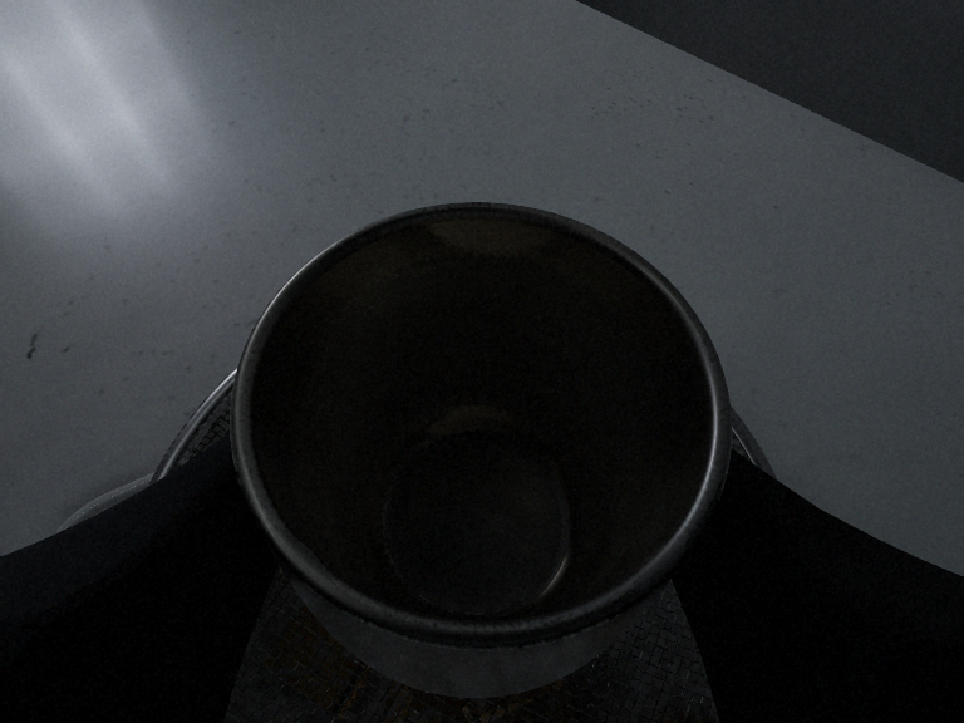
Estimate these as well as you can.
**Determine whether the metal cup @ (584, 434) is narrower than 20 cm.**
yes

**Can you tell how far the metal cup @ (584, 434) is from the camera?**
132 mm

